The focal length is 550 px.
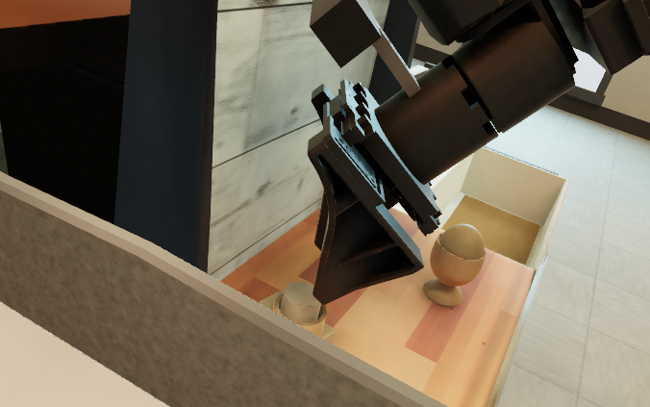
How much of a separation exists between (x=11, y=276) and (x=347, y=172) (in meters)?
0.162

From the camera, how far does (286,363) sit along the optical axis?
6.48 inches

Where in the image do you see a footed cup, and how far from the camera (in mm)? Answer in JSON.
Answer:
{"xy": [445, 288], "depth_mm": 516}

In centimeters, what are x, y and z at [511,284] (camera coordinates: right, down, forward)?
(20.0, 8.7, 57.3)

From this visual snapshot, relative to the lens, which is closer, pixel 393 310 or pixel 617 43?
pixel 617 43

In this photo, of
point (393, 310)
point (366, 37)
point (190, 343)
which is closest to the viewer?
point (190, 343)

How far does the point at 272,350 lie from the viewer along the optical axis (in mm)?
165

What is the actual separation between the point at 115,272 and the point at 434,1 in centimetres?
20.5

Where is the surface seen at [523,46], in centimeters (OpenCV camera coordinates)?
(10.7, -8.4, 29.6)

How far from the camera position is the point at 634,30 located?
10.64 inches

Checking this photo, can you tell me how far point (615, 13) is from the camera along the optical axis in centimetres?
27.0

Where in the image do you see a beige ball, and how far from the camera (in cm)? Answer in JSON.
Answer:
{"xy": [469, 244], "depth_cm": 48.3}

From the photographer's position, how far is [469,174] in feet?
3.152

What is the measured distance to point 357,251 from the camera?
340 mm

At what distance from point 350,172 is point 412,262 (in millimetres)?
75

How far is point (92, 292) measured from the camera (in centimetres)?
20.1

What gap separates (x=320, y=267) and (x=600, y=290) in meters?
1.585

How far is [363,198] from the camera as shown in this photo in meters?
0.303

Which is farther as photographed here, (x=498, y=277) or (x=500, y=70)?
(x=498, y=277)
